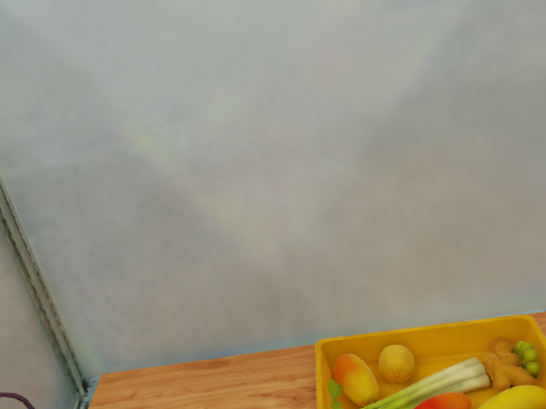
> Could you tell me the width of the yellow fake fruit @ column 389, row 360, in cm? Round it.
Something like 6cm.
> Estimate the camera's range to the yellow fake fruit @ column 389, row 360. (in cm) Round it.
I'd estimate 108cm.
